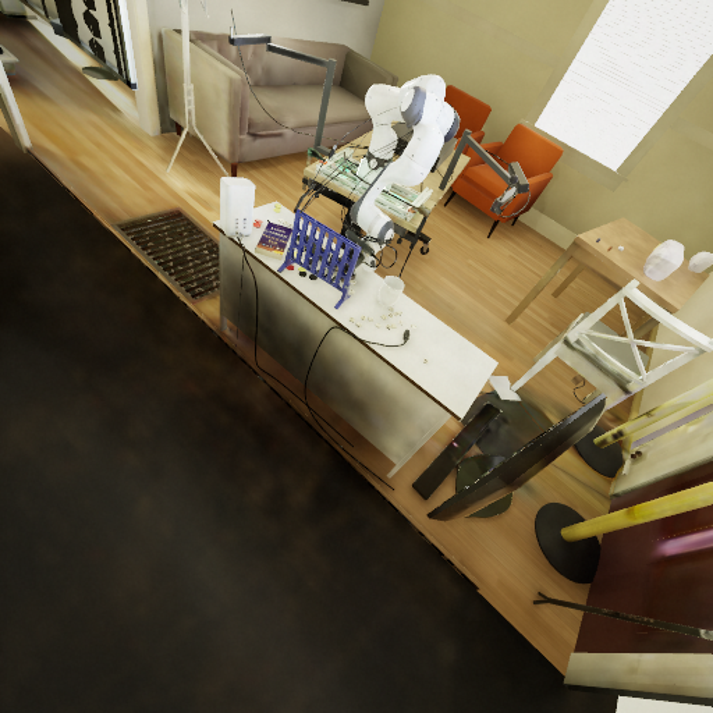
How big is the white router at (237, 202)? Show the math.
Real size ≈ 18.4 cm
Endpoints: (237, 178), (237, 230)
Size in the image = 230 − 178 = 52 px
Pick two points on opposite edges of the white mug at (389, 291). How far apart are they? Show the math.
Real size ≈ 12.4 cm
Endpoints: (383, 306), (397, 277)
Size in the image = √((397 − 383)² + (306 − 277)²) = 32 px
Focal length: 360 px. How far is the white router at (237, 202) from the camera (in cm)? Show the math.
Depth = focal length × real size / size in the image = 360 × 18.4 / 52 = 127.4 cm
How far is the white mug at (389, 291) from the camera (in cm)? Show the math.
Depth = focal length × real size / size in the image = 360 × 12.4 / 32 = 139.5 cm
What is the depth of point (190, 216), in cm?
238.8
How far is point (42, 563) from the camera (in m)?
1.145
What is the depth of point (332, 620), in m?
1.269
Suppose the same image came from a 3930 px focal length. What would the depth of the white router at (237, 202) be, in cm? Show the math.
Depth = focal length × real size / size in the image = 3930 × 18.4 / 52 = 1390.6 cm
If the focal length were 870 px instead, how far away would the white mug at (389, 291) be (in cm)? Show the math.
Depth = focal length × real size / size in the image = 870 × 12.4 / 32 = 337.1 cm
